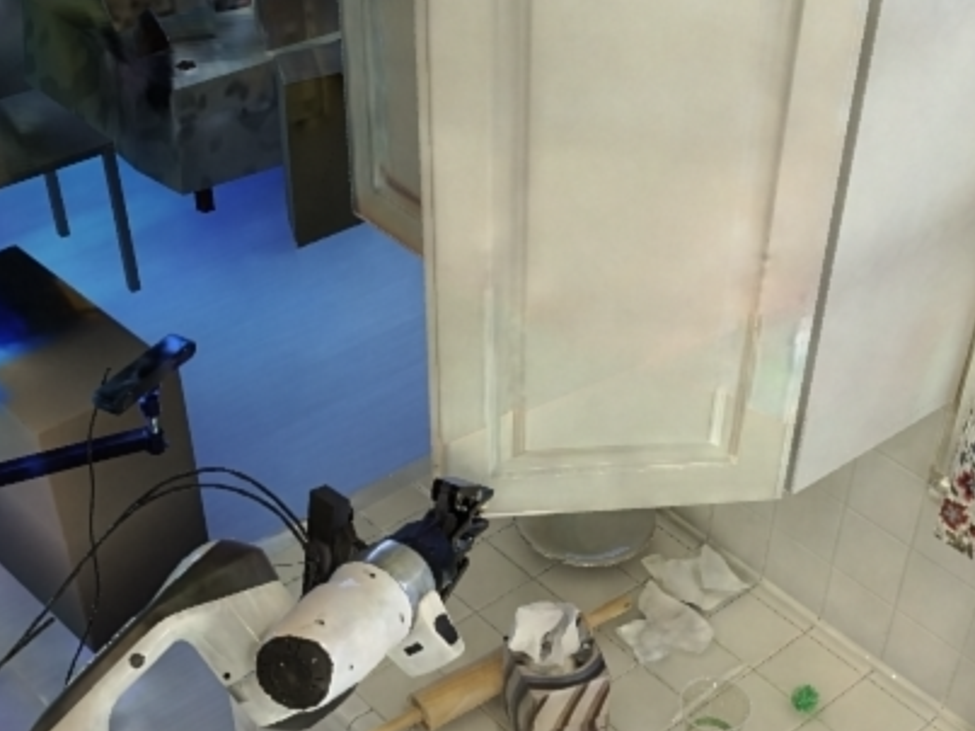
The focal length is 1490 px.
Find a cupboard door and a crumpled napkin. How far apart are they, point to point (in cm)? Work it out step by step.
Cupboard door: at (622, 347), depth: about 143.4 cm
Crumpled napkin: at (693, 574), depth: about 216.5 cm
Offset in the image plane: about 25.5 cm
Depth offset = 216.5 - 143.4 = 73.1 cm
Straight-line distance = sqrt(offset in the image plane^2 + depth offset^2) = sqrt(25.5^2 + 73.1^2) = 77.4 cm
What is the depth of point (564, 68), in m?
1.230
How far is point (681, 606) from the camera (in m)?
2.144
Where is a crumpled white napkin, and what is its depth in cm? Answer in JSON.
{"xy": [666, 613], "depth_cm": 213.3}
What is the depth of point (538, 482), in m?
1.538
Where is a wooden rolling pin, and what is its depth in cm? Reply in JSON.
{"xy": [434, 708], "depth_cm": 193.9}
